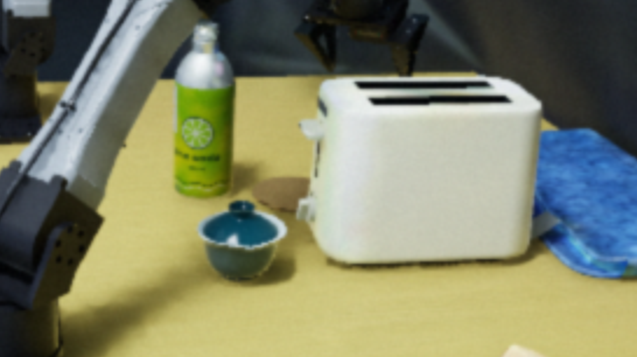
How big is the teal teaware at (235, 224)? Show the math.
Real span ≈ 6.7 cm
Edge pixels: (205, 224), (274, 224)
Apparent span = 274 - 205 = 69 px
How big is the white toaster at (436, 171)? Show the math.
Real span ≈ 22.8 cm
Edge pixels: (310, 171), (536, 171)
Apparent span = 536 - 310 = 226 px
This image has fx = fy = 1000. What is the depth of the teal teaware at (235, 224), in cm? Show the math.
Depth = focal length × real span / apparent span = 1000 × 6.7 / 69 = 97.1 cm
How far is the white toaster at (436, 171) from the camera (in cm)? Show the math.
Depth = focal length × real span / apparent span = 1000 × 22.8 / 226 = 100.9 cm
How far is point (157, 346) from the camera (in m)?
0.861
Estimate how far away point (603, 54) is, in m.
1.284
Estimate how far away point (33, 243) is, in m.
0.753
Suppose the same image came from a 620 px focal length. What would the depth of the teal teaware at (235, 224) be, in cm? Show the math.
Depth = focal length × real span / apparent span = 620 × 6.7 / 69 = 60.2 cm
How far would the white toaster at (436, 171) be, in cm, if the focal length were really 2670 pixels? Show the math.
Depth = focal length × real span / apparent span = 2670 × 22.8 / 226 = 269.4 cm
